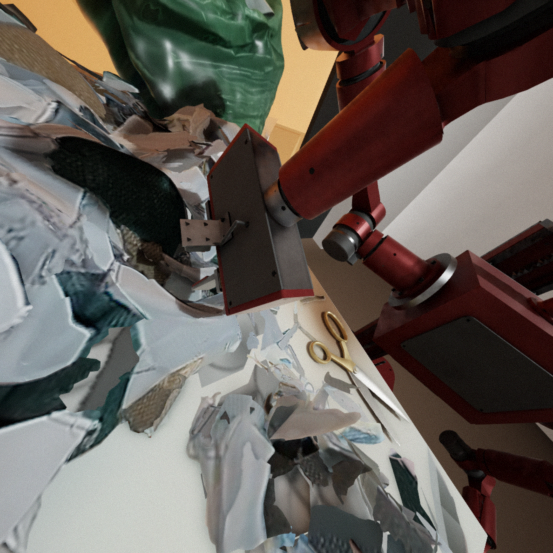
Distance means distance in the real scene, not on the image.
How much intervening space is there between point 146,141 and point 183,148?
7.4cm

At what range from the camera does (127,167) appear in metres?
0.189

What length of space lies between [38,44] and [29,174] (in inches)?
10.20

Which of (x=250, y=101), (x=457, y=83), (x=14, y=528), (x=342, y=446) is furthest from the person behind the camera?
(x=250, y=101)

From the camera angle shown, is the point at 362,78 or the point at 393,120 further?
the point at 362,78

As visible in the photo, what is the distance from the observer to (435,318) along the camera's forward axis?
0.405 metres

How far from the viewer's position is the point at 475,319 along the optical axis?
361mm

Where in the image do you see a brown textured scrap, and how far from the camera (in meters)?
(155, 410), 0.214 meters

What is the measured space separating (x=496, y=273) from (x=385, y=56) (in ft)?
4.526

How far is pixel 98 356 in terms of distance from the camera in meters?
0.199

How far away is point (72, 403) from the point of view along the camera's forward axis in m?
0.177

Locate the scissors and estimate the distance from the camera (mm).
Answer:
(346, 362), 338 mm

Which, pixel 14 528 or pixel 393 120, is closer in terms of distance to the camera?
pixel 393 120

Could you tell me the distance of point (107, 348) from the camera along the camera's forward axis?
20.2 cm

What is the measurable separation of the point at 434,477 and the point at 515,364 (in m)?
0.273

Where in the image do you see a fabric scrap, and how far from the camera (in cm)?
(154, 253), 22.2 cm

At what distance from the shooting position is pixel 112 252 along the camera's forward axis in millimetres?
183

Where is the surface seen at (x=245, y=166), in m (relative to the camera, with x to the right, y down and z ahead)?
(-0.027, -0.096, 0.163)

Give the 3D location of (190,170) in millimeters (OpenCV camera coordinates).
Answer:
(-133, -163, 289)

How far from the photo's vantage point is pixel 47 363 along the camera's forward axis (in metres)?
0.171
